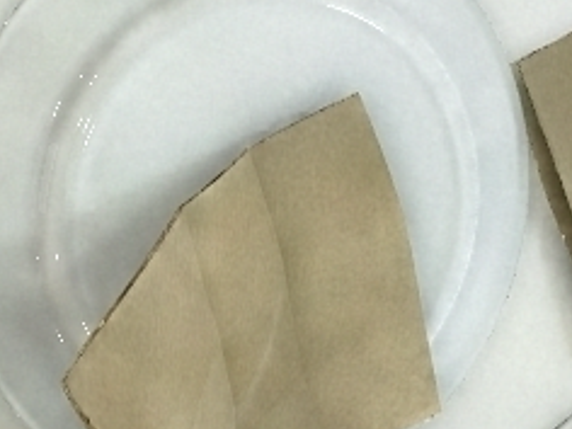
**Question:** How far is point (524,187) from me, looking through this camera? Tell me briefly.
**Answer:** Roughly 0.351 m.

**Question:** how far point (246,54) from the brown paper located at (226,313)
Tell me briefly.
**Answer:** About 0.078 m, straight-line.

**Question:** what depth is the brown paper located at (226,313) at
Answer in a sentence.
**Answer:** The camera is 0.258 m from the brown paper located at (226,313).

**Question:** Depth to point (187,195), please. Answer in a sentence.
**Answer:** Its depth is about 0.291 m.

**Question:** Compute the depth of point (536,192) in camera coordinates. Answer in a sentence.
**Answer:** I'd estimate 0.356 m.

